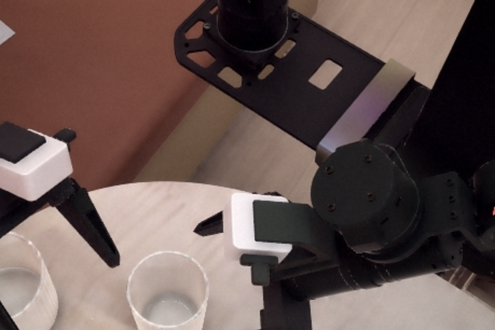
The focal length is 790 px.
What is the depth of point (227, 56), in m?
1.003
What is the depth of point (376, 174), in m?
0.487
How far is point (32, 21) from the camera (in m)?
1.304
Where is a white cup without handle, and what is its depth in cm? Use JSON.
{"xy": [154, 300], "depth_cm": 78.9}
